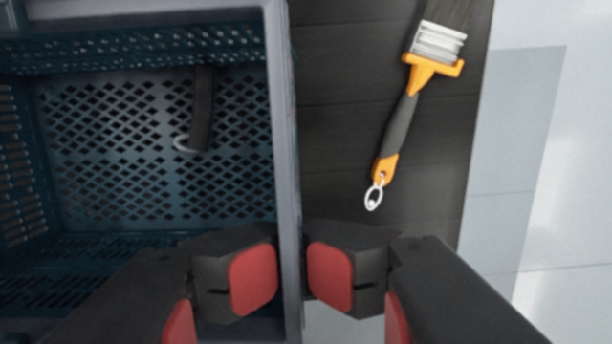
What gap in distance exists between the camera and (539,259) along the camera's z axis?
1307 millimetres

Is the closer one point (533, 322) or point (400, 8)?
point (400, 8)

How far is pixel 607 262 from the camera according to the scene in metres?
1.336

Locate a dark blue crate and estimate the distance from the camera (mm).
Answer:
[76,268], 259 mm

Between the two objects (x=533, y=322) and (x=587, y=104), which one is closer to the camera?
(x=587, y=104)

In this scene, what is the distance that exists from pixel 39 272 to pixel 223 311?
21.3 cm

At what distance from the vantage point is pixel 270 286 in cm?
16.7

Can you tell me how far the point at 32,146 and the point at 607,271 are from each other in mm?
2005

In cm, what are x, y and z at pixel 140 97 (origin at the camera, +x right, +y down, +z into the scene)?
(-16.4, -7.3, 29.8)

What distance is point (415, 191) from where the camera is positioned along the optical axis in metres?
0.377

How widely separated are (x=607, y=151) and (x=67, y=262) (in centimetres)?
161.3

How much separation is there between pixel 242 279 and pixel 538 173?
135.9cm

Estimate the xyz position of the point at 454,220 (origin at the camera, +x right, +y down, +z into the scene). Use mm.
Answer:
(196, 64, 397)

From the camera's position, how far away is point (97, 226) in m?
0.333

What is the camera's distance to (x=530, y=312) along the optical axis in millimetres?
1423

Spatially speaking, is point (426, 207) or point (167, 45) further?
point (426, 207)

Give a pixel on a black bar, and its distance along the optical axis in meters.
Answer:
[204, 100], 0.279 meters

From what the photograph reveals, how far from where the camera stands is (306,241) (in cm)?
16.7

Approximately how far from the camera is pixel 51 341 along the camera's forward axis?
3.71 inches
